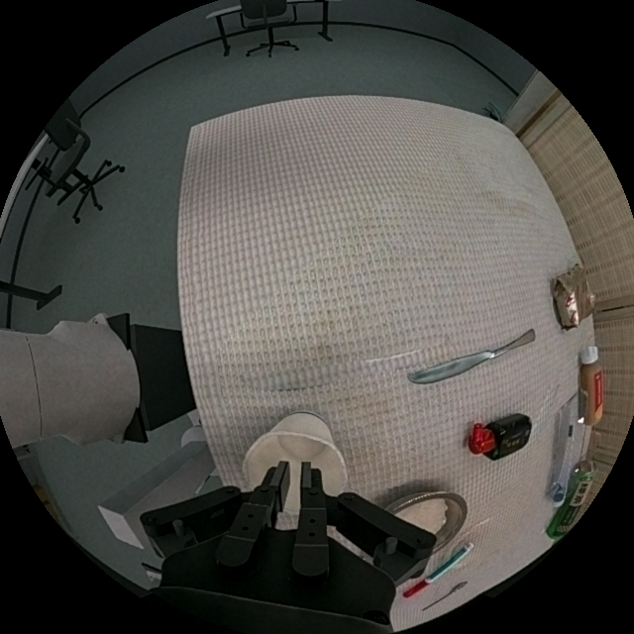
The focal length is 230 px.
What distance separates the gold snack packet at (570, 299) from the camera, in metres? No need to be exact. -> 0.20 metres.
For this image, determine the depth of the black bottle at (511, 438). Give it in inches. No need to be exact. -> 7 inches.
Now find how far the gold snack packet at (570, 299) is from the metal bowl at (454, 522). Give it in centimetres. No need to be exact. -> 36 centimetres.
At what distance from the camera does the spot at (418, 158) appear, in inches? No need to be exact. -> 10 inches.
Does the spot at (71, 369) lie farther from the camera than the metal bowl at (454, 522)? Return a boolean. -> False
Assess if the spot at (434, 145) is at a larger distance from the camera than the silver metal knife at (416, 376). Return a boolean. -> True
